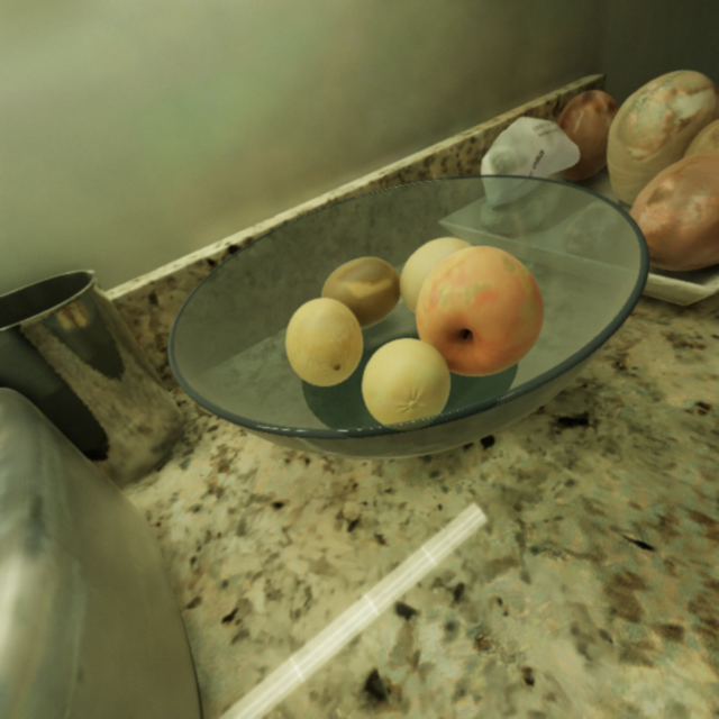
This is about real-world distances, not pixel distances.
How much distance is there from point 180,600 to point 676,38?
927 millimetres

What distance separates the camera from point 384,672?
19.6 cm

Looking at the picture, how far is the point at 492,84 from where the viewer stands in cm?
48.9

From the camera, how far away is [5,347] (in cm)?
24.3

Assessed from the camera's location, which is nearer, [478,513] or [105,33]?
[478,513]

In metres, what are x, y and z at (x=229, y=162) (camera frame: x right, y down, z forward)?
(-0.111, -0.169, 0.370)

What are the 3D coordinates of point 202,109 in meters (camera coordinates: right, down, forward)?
(-0.124, -0.198, 0.343)

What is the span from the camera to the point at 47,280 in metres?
0.31

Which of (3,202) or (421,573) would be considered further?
(3,202)

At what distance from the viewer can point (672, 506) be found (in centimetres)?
22.4

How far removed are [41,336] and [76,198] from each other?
0.426ft

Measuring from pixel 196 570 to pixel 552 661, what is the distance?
193 millimetres

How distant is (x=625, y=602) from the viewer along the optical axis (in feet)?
0.64

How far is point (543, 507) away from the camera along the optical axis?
23.8 centimetres

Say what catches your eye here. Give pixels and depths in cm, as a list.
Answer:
- white bag (543, 155): 42.9 cm
- yellow lemon (415, 387): 24.4 cm

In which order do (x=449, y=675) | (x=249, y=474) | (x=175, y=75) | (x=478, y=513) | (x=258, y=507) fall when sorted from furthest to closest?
1. (x=175, y=75)
2. (x=249, y=474)
3. (x=258, y=507)
4. (x=478, y=513)
5. (x=449, y=675)

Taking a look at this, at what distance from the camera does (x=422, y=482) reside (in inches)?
10.54

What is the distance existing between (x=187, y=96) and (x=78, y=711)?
373mm
